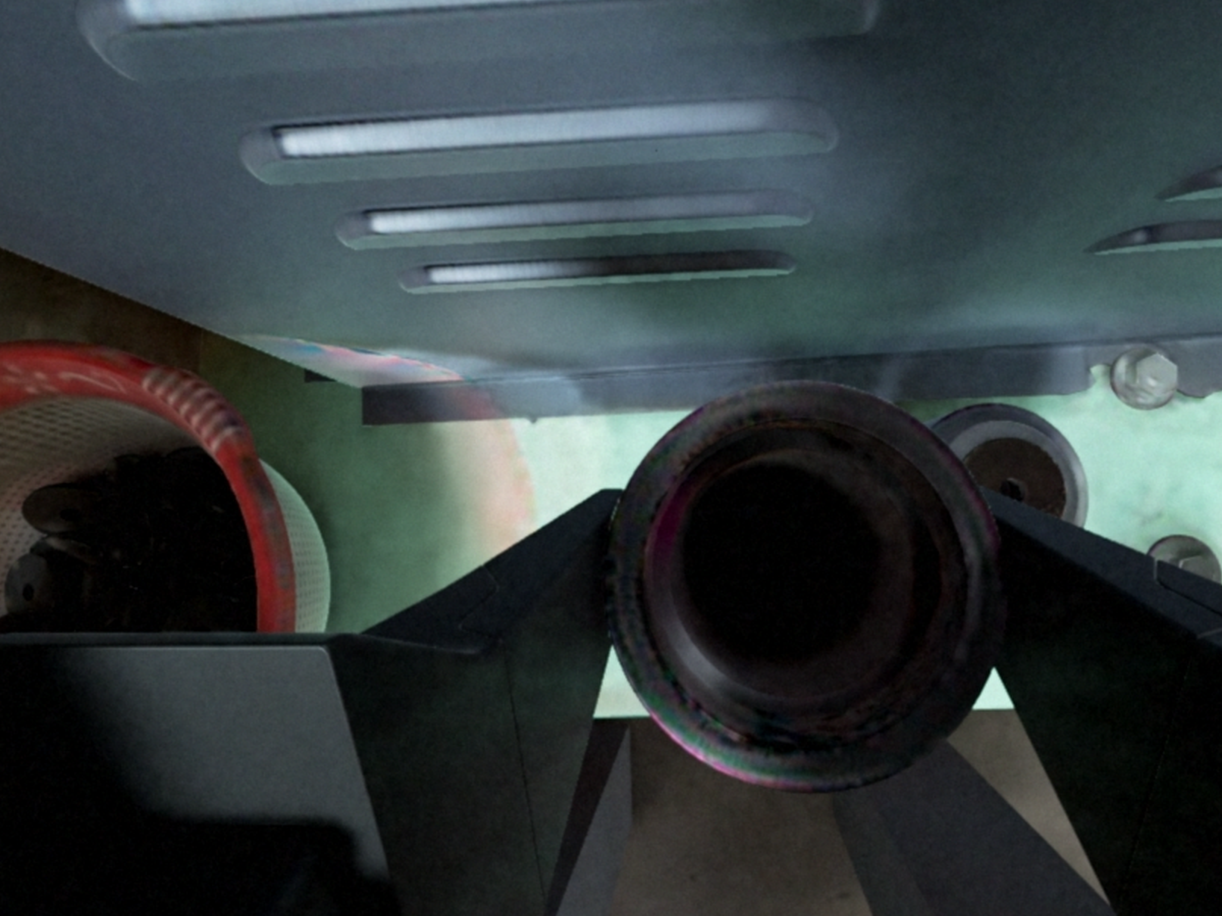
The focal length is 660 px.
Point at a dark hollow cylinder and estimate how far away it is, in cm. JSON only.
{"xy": [748, 582], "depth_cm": 15.9}
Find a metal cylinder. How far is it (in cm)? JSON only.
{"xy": [1009, 423], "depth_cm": 19.1}
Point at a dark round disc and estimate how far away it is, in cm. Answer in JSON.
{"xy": [31, 592], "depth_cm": 26.9}
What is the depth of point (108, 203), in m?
0.133
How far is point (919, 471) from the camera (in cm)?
9.0
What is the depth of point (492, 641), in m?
0.062
